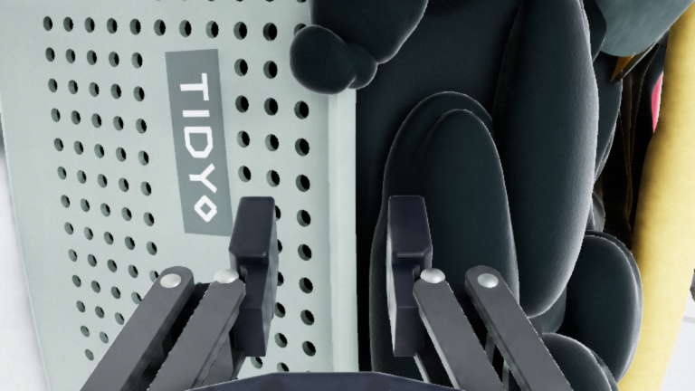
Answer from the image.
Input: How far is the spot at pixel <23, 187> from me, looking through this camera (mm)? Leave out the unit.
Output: 286
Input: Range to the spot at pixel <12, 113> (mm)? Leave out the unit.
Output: 279
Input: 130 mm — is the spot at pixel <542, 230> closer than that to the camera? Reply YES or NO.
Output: NO
